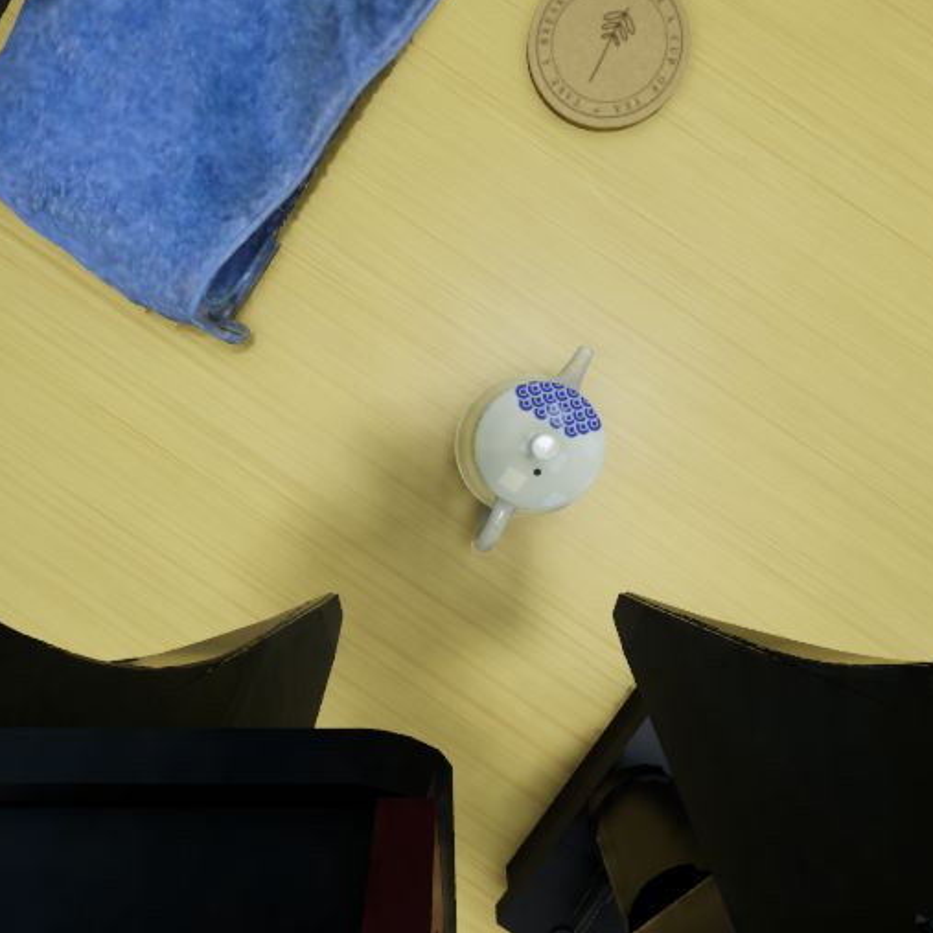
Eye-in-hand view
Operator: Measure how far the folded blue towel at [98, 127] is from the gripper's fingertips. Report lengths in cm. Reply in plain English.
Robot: My estimate: 32.0 cm.
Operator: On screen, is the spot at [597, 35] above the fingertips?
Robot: Yes.
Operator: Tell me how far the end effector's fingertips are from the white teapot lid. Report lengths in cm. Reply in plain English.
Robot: Roughly 8.4 cm.
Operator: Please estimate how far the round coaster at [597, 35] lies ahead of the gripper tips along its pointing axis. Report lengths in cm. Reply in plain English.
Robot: Around 27.6 cm to go.
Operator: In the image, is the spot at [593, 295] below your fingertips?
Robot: No.
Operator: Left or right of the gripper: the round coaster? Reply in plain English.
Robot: That's right.
